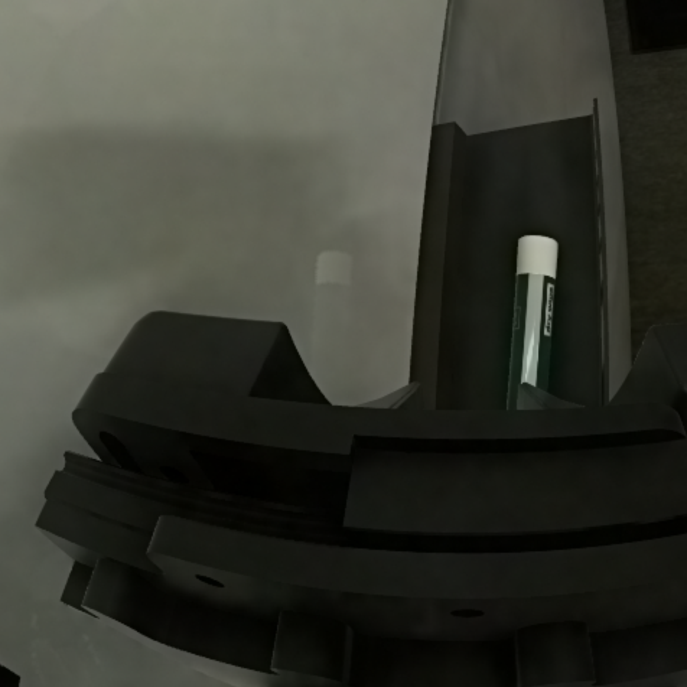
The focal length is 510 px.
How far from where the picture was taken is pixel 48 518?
4.8 cm

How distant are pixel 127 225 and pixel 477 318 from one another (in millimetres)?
156

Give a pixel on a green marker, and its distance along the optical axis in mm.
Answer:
[527,298], 190 mm

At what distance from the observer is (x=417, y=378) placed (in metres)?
0.218

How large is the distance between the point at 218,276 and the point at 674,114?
1.222m

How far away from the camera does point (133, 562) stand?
4.4 centimetres

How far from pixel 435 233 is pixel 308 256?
8.1cm

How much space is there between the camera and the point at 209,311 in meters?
0.135

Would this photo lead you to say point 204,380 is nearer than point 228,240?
Yes

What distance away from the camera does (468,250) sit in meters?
0.229

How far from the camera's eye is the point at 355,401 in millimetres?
187

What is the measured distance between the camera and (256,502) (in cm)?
4.7

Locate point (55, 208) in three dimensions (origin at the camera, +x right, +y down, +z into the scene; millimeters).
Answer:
(-63, -23, 97)

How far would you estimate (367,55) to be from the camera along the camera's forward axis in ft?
0.601

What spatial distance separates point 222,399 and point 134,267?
0.080 metres

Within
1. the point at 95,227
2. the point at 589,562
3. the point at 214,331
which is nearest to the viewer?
the point at 589,562

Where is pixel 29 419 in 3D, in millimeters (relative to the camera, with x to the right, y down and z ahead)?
(-66, 20, 96)

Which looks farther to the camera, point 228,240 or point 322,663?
point 228,240
